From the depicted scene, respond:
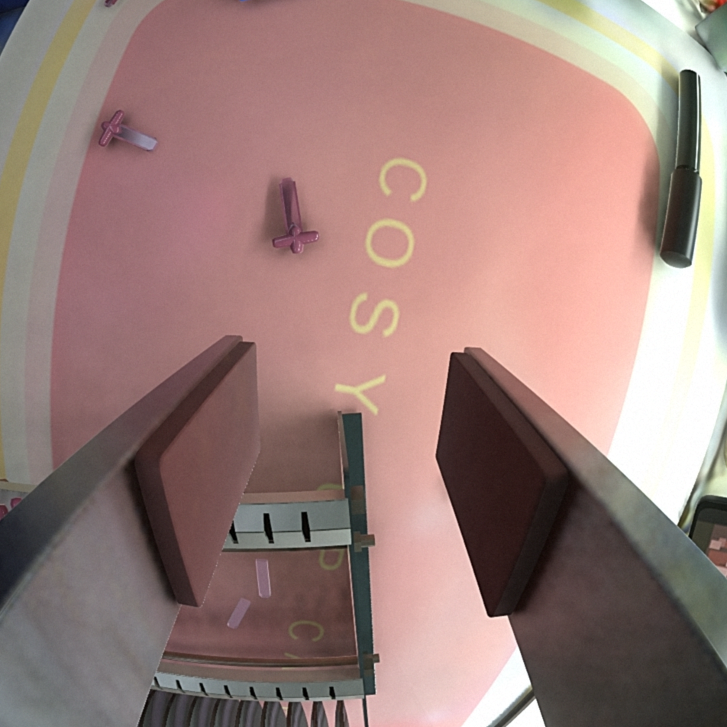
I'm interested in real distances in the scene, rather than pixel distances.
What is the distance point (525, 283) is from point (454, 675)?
0.243 m

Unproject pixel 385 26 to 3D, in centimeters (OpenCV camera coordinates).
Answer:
(1.0, -15.3, 13.4)

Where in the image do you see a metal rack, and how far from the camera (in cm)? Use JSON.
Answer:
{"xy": [327, 508], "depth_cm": 10.1}

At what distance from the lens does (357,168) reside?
0.145 m

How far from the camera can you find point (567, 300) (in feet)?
0.535

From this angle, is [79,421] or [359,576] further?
[359,576]

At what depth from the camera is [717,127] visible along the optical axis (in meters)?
0.156

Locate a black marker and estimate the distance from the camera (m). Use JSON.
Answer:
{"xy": [694, 101], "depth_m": 0.136}

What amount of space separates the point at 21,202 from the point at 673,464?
0.389 metres

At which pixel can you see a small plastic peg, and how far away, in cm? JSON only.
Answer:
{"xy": [289, 194], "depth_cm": 14.1}

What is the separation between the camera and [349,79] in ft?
0.452

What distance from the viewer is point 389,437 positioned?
16.5 centimetres

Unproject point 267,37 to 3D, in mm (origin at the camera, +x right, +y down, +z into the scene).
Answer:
(-42, -144, 130)

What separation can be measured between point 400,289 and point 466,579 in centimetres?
15.2

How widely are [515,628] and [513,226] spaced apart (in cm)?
15.5

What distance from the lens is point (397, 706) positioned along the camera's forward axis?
7.92 inches

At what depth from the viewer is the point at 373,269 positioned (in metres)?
0.153

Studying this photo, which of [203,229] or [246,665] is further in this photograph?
[246,665]

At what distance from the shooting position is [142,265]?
0.142 m
